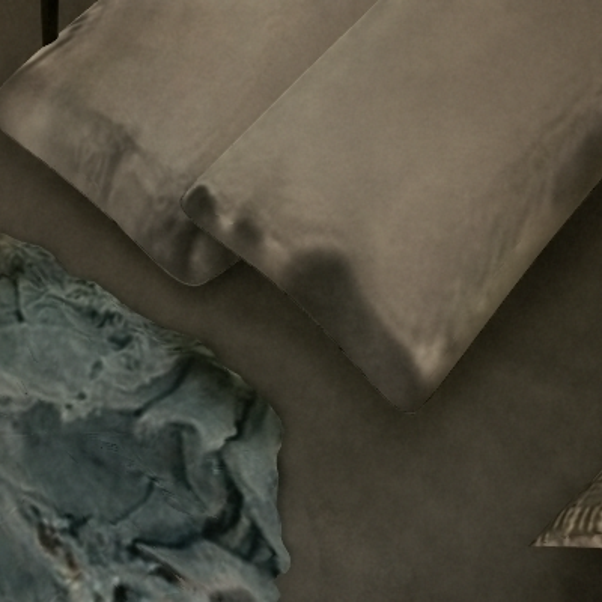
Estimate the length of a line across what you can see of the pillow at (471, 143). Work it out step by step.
True size ~ 33.3 cm
Endpoints: (348, 30), (562, 227)
Size in the image = sqrt((562 - 348)**2 + (227 - 30)**2) = 291 px
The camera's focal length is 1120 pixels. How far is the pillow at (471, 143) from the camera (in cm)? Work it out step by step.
Depth = focal length * true size / size in the image = 1120 * 33.3 / 291 = 128.2 cm
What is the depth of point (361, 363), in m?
1.25
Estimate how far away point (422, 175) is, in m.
1.23
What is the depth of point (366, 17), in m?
1.32
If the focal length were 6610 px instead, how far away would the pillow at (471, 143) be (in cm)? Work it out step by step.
Depth = focal length * true size / size in the image = 6610 * 33.3 / 291 = 756.4 cm
